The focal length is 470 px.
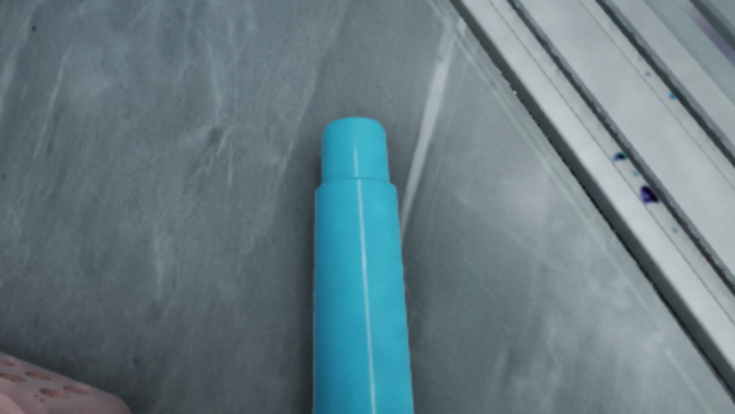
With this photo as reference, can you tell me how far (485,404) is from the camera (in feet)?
0.560

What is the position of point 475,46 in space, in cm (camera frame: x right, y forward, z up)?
(4.5, 19.8, 6.7)

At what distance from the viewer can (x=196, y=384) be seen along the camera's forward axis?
0.180 metres

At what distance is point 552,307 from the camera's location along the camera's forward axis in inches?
6.91

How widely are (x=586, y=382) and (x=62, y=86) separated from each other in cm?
25.5

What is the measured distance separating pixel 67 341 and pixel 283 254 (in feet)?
0.325

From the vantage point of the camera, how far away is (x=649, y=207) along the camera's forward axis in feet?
0.620

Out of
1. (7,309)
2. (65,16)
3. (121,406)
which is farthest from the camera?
(65,16)

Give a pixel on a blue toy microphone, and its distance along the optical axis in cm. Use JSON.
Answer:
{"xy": [359, 251], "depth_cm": 15.3}

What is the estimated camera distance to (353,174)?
0.163 meters

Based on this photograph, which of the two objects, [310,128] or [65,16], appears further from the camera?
[65,16]

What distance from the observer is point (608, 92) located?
19.3cm

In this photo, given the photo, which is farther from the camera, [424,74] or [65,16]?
[65,16]

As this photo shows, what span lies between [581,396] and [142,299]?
17.2cm

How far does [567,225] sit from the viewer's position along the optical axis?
181 mm

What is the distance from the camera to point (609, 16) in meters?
0.207

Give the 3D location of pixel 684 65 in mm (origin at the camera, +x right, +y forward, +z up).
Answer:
(125, 193, 56)

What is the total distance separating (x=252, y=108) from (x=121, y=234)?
0.258 ft
